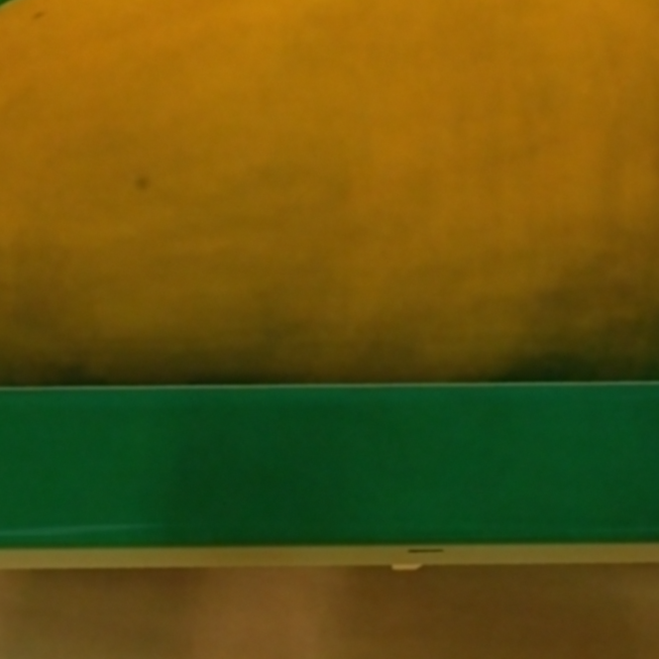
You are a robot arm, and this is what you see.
In camera coordinates, point x=362, y=372 has a depth of 11.4 centimeters.
Point x=529, y=618 appears at a camera distance of 15.5 centimeters.
Looking through the camera, point x=491, y=606 is about 15.5 centimeters away.
In the real scene, point x=186, y=592 and point x=491, y=606 are separated by 3.4 centimeters, point to point.
From point x=69, y=138 to point x=430, y=242 it is 3.0 centimeters.
Along the camera's viewing axis, point x=186, y=592 is 15.7 centimeters out.
Relative to the camera, point x=69, y=138 sits at a depth of 11.2 centimeters.
Measured in 3D, the distance from point x=362, y=372 to point x=529, y=618 is 5.3 centimeters.
